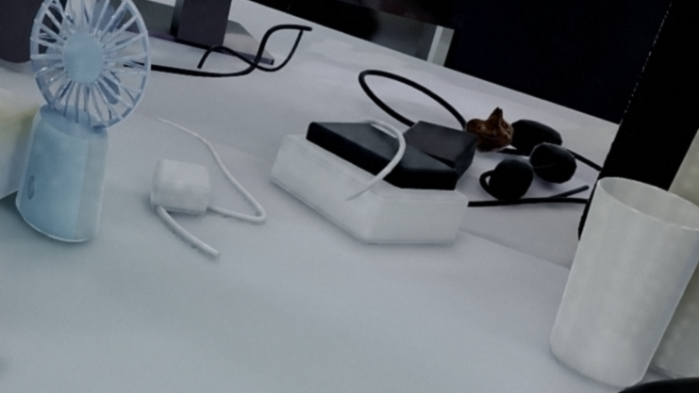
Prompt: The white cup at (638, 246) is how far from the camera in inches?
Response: 23.9 inches

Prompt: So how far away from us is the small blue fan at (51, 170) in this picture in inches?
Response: 23.3 inches

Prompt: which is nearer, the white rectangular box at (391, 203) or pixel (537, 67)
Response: the white rectangular box at (391, 203)

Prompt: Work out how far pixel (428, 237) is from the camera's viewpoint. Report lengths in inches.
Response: 30.3 inches

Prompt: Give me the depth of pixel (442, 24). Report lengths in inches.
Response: 46.6 inches

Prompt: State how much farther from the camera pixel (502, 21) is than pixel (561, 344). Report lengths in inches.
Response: 15.3 inches

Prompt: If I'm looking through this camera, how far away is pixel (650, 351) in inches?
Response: 25.1 inches

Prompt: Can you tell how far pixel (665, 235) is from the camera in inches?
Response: 23.7 inches

